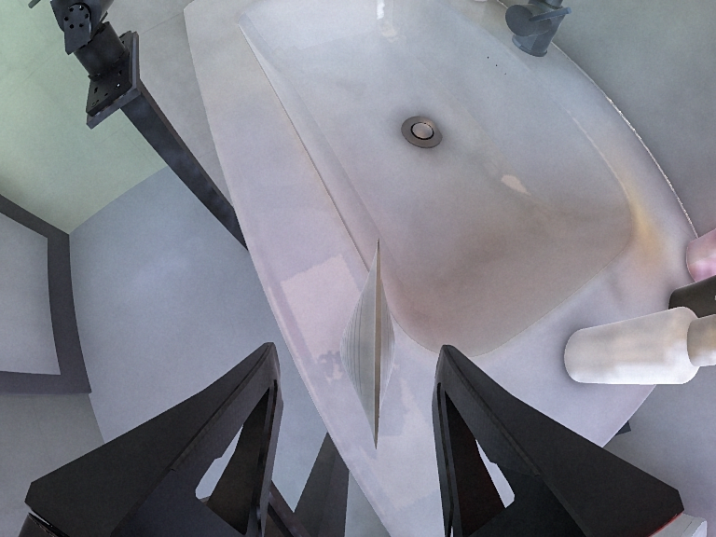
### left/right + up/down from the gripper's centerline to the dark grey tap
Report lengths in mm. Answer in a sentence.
Adjust 206 millimeters to the right and 203 millimeters up.

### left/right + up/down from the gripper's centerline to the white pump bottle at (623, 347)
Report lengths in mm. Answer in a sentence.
Adjust 154 millimeters to the right and 29 millimeters down.

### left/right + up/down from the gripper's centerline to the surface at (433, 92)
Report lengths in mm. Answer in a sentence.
Adjust 115 millimeters to the right and 112 millimeters up.

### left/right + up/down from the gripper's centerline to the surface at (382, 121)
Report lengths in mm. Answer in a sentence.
Adjust 34 millimeters to the right and 62 millimeters up.

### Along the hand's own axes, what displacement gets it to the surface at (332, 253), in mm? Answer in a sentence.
Using the gripper's own axes, the move from the fingertips to the surface at (332, 253) is 17 millimeters to the left, 20 millimeters down and 122 millimeters forward.

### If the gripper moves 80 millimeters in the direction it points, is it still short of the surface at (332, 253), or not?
yes

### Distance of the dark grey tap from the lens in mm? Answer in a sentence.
It's about 231 millimeters away.

